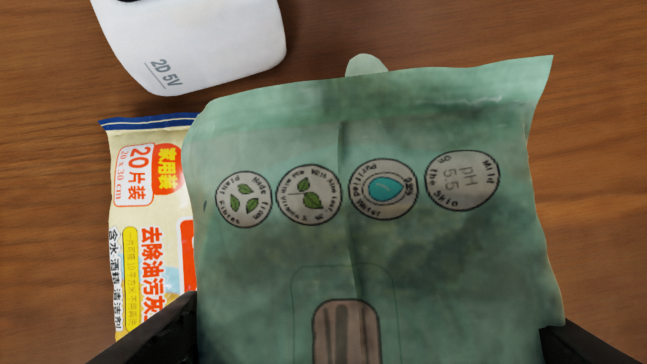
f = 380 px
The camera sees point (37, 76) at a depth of 249mm.
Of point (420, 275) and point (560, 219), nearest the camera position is point (420, 275).
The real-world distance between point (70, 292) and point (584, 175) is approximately 328mm.
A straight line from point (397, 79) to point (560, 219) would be 215mm long.
